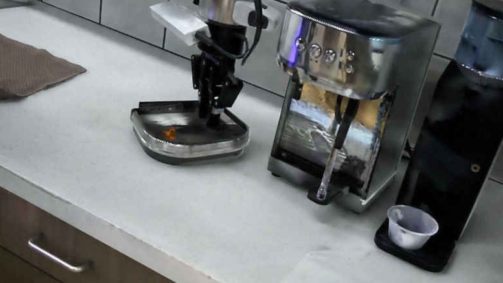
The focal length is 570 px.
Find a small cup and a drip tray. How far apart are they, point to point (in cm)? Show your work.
Small cup: pixel (406, 224), depth ~ 87.2 cm
Drip tray: pixel (171, 130), depth ~ 93.9 cm
Difference across the image ~ 40.2 cm
Depth difference = 93.9 - 87.2 = 6.7 cm
Distance = sqrt(difference across the image**2 + depth difference**2) = sqrt(40.2**2 + 6.7**2) = 40.8 cm
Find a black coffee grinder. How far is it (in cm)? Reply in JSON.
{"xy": [459, 139], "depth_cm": 84.6}
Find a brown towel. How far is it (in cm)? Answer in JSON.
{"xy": [4, 81], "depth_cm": 104.5}
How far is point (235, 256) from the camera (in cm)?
75.4
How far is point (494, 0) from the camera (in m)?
0.849
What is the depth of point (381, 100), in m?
0.838
